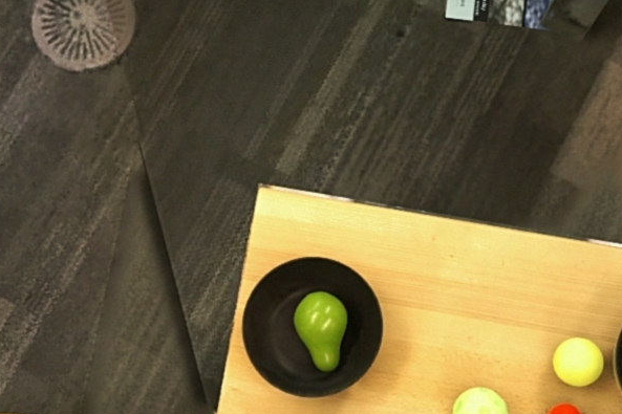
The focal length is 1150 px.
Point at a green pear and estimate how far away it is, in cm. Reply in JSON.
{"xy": [314, 312], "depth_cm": 137.8}
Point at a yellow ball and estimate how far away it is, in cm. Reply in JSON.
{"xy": [585, 356], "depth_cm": 137.1}
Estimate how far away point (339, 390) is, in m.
1.360
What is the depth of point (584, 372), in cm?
137.1
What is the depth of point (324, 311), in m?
1.377
